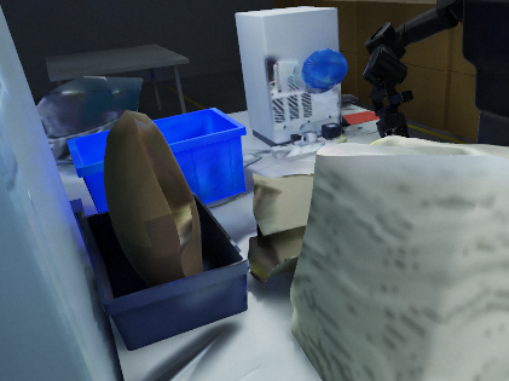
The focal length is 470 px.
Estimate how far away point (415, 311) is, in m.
0.61
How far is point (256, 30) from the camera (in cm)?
163.7
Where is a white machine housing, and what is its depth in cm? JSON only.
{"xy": [278, 42], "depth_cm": 163.0}
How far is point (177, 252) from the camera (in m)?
0.85
